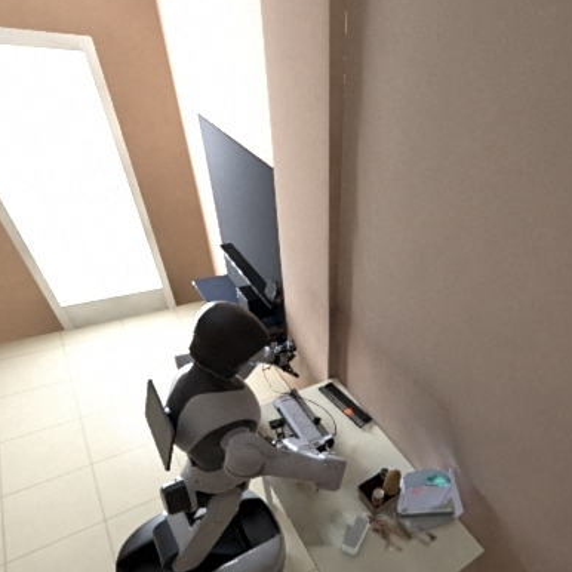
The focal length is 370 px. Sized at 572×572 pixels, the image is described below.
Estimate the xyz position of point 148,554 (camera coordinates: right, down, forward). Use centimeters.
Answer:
(-69.5, 129.4, 179.6)

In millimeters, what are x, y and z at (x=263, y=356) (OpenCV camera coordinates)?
(-114, 320, 1821)

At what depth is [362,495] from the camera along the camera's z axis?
1403mm

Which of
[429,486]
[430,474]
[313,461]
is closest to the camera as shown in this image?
[313,461]

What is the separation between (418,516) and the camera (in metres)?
1.32

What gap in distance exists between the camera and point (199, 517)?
6.112 feet

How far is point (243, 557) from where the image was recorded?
5.421 ft

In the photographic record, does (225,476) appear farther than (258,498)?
No

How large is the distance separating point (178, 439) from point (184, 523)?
0.60 m

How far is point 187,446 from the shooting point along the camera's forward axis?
124.4cm

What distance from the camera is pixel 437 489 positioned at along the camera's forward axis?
4.090ft

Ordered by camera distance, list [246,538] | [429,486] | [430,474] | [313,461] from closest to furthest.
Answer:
[313,461]
[429,486]
[430,474]
[246,538]

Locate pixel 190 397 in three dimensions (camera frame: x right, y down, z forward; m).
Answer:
(-0.297, 0.344, 1.230)

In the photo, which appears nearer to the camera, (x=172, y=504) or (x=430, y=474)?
(x=430, y=474)

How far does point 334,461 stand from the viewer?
1165mm

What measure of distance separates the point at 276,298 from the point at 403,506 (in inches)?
60.98

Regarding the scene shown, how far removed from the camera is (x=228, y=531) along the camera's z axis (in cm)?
187.4

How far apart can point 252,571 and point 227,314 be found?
1312 mm

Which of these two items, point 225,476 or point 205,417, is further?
point 225,476

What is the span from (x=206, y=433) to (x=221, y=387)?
0.15 metres

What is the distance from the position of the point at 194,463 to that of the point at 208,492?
0.505 ft

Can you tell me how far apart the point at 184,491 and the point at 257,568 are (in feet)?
1.97

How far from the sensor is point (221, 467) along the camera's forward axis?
4.488 ft
